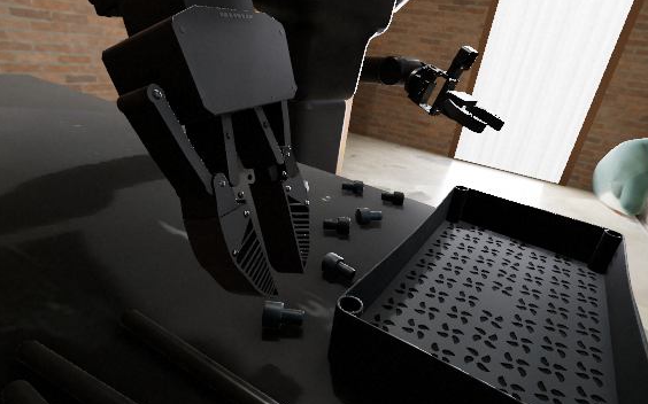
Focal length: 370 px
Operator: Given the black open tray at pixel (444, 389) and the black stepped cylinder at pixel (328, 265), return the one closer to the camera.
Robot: The black open tray
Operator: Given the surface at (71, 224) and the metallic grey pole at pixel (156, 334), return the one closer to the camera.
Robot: The metallic grey pole at pixel (156, 334)
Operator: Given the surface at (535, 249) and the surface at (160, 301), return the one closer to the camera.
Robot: The surface at (160, 301)
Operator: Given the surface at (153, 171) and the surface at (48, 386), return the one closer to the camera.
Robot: The surface at (48, 386)
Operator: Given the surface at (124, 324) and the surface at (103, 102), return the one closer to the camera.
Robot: The surface at (124, 324)
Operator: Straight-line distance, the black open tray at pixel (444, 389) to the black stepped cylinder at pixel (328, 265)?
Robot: 159 millimeters
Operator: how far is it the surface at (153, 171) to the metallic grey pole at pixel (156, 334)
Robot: 346 millimeters
